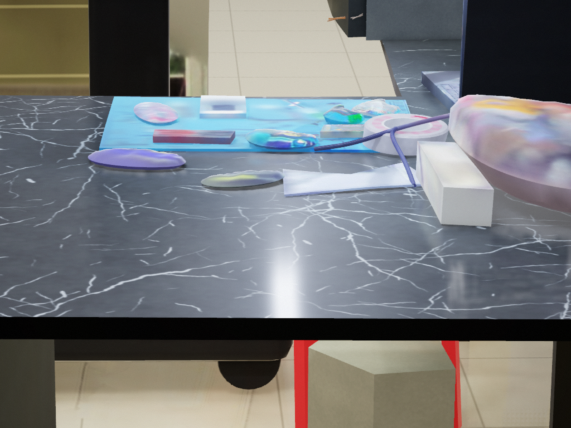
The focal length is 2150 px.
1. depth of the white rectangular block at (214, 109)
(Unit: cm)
332 centimeters.
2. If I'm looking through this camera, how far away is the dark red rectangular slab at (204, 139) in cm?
315 centimeters.
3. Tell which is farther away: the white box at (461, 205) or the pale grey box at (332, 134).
The pale grey box.
